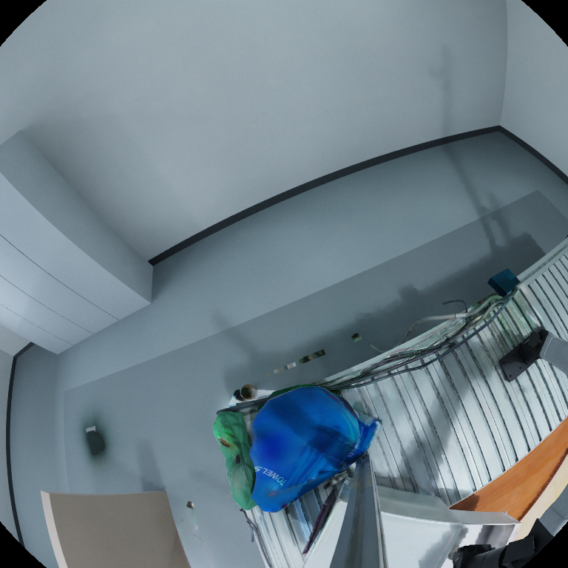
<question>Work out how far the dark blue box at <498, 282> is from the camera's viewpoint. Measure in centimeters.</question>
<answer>roughly 54.4 centimetres</answer>
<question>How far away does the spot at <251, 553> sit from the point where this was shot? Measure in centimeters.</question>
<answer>roughly 85.1 centimetres</answer>
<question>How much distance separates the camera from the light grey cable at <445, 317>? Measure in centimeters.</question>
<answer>roughly 58.7 centimetres</answer>
